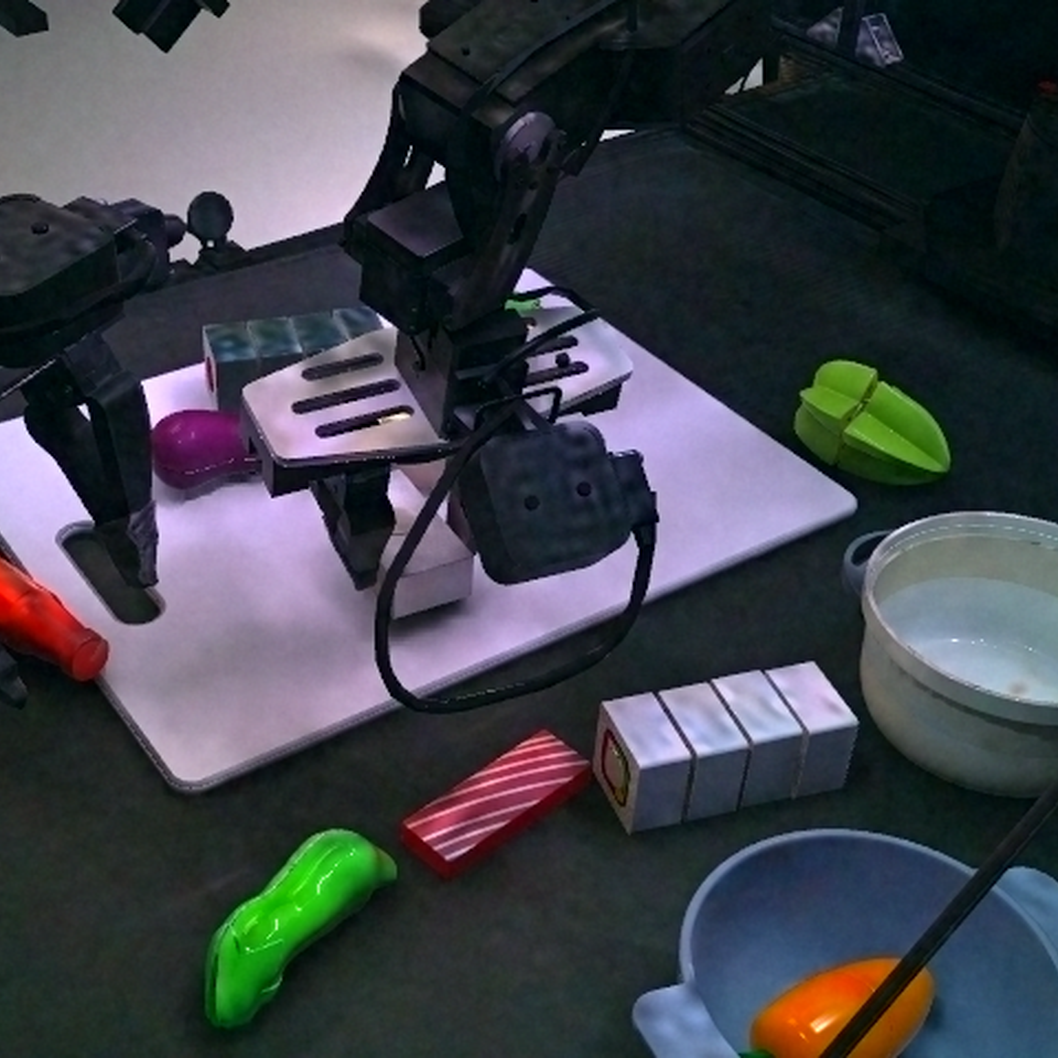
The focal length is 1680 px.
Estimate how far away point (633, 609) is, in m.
0.582
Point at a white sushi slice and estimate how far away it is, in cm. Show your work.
Pixel: (754, 717)
Endpoints: (748, 672), (776, 799)
Span in pixels = √((776 - 748)² + (799 - 672)²) = 130 px
Actual span ≈ 5.0 cm
Distance = focal length × actual span / span in pixels = 1680 × 5.0 / 130 = 64.6 cm
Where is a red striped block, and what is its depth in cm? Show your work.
Pixel: (463, 825)
Endpoints: (477, 773), (517, 834)
Span in pixels = √((517 - 477)² + (834 - 773)²) = 73 px
Actual span ≈ 2.8 cm
Distance = focal length × actual span / span in pixels = 1680 × 2.8 / 73 = 64.4 cm
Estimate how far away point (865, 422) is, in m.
0.808
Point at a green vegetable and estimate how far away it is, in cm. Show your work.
Pixel: (340, 876)
Endpoints: (216, 996), (372, 844)
Span in pixels = √((372 - 216)² + (996 - 844)²) = 218 px
Actual span ≈ 7.7 cm
Distance = focal length × actual span / span in pixels = 1680 × 7.7 / 218 = 59.3 cm
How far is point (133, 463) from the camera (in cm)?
60.4
